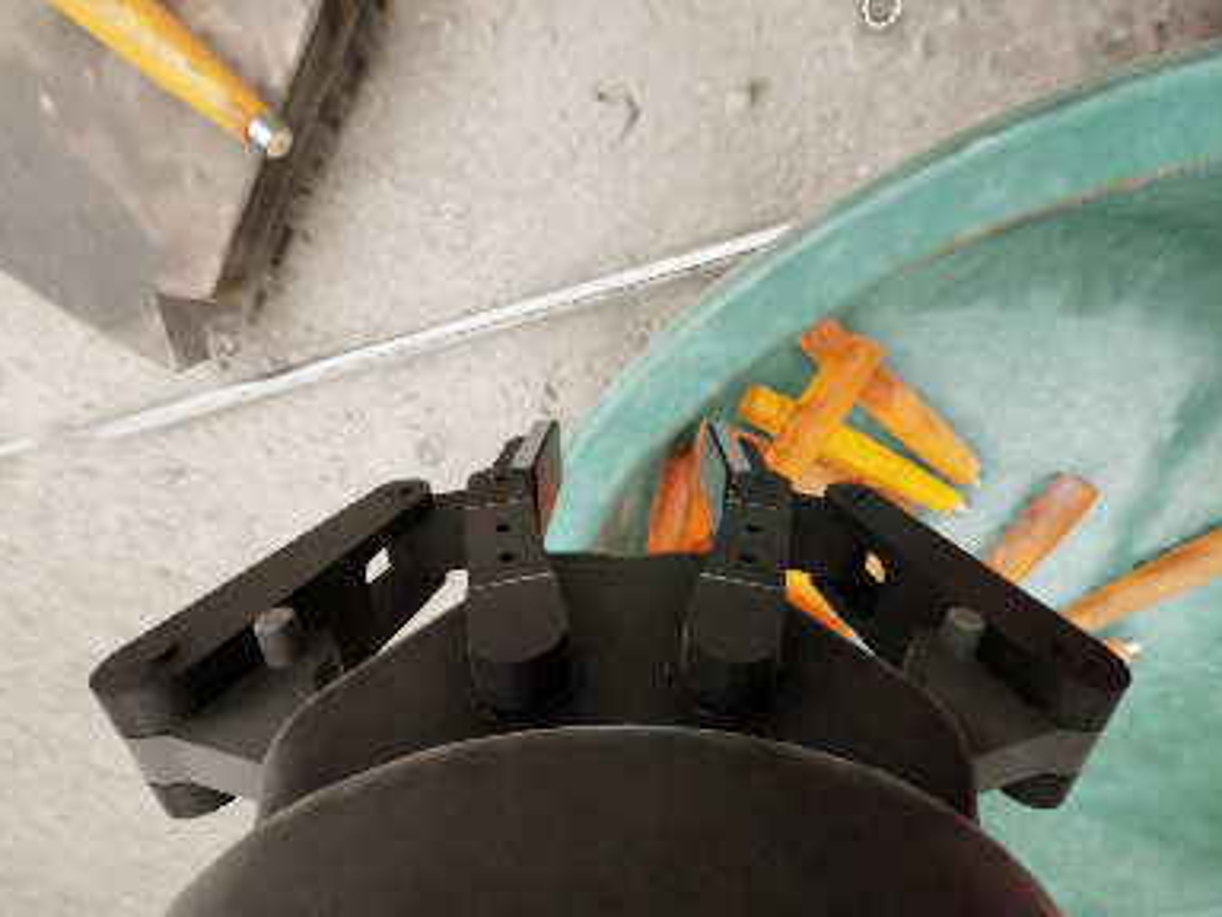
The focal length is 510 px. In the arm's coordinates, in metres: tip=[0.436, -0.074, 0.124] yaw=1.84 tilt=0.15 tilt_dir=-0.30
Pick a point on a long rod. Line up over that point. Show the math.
Long rod: pixel (644, 272)
Going straight down, the gripper lands at: (642, 397)
Error right in the picture ≈ -0.010 m
Error up in the picture ≈ 0.012 m
Picture right, in the arm's axes = (cos(yaw), sin(yaw)) = (cos(1.84), sin(1.84)) = (-0.266, 0.964)
Picture up, in the arm's axes = (-sin(yaw), cos(yaw)) = (-0.964, -0.266)
Move = error right × picture right + error up × picture up = -0.010 × (-0.266, 0.964) + 0.012 × (-0.964, -0.266) = (-0.009, -0.013) m
Target = tip + move = (0.436, -0.074) + (-0.009, -0.013) = (0.427, -0.087) m
Distance to move = √((-0.009)² + (-0.013)²) = 0.016 m
Lined up to begin with (within 0.02 m)? 0.016 < 0.02, so yes
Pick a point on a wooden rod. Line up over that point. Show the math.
Wooden rod: pixel (673, 504)
Going straight down, the gripper lands at: (642, 397)
Error right in the picture ≈ 0.015 m
Error up in the picture ≈ -0.122 m
Picture right, in the arm's axes = (cos(yaw), sin(yaw)) = (cos(1.84), sin(1.84)) = (-0.266, 0.964)
Picture up, in the arm's axes = (-sin(yaw), cos(yaw)) = (-0.964, -0.266)
Move = error right × picture right + error up × picture up = 0.015 × (-0.266, 0.964) + (-0.122) × (-0.964, -0.266) = (0.114, 0.047) m
Target = tip + move = (0.436, -0.074) + (0.114, 0.047) = (0.550, -0.027) m
Distance to move = √(0.114² + 0.047²) = 0.123 m
Lined up to begin with (within 0.02 m)? 0.123 ≥ 0.02, so no
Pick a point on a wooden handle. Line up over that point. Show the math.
Wooden handle: pixel (793, 453)
Going straight down, the gripper lands at: (642, 397)
Error right in the picture ≈ 0.090 m
Error up in the picture ≈ -0.083 m
Picture right, in the arm's axes = (cos(yaw), sin(yaw)) = (cos(1.84), sin(1.84)) = (-0.266, 0.964)
Picture up, in the arm's axes = (-sin(yaw), cos(yaw)) = (-0.964, -0.266)
Move = error right × picture right + error up × picture up = 0.090 × (-0.266, 0.964) + (-0.083) × (-0.964, -0.266) = (0.056, 0.109) m
Target = tip + move = (0.436, -0.074) + (0.056, 0.109) = (0.492, 0.035) m
Distance to move = √(0.056² + 0.109²) = 0.123 m
Lined up to begin with (within 0.02 m)? 0.123 ≥ 0.02, so no
